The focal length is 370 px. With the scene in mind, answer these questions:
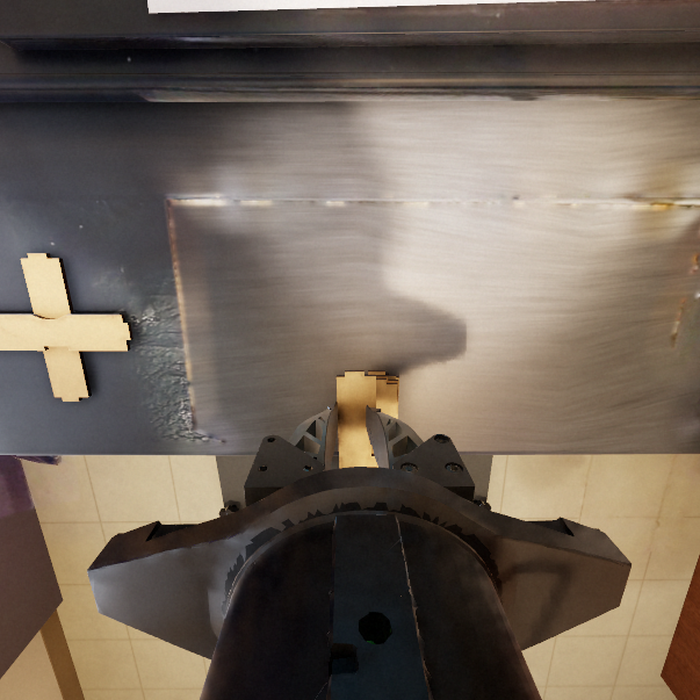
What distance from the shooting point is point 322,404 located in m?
0.24

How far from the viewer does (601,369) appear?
0.759ft

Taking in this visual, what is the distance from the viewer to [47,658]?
1.24 metres

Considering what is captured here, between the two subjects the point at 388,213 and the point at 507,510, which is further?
the point at 507,510

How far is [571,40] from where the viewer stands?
16.0cm

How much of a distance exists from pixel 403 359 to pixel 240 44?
0.566 feet

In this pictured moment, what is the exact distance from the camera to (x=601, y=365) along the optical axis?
231 millimetres

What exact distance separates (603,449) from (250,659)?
0.861 ft

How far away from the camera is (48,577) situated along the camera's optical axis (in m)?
1.20

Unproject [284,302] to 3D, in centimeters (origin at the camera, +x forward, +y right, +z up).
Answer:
(22.0, -3.8, 2.8)

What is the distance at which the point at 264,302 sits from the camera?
0.720 ft

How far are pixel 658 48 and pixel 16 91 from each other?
0.29 metres

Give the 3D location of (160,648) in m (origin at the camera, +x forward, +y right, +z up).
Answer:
(1.328, -0.681, -1.071)

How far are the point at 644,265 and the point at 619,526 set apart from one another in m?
1.33

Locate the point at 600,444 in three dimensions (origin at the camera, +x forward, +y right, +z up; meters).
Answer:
(0.246, 0.166, -0.062)

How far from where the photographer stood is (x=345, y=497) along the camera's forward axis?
0.09 metres

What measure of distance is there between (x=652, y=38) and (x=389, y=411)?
0.21m

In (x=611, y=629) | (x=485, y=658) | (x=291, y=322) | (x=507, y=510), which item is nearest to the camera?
(x=485, y=658)

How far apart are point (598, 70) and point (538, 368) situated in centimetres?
15.1

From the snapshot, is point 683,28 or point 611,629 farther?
point 611,629

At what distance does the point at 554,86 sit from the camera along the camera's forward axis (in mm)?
172

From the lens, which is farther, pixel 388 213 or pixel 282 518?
pixel 388 213

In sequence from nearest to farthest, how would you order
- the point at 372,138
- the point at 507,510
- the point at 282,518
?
the point at 282,518 < the point at 372,138 < the point at 507,510
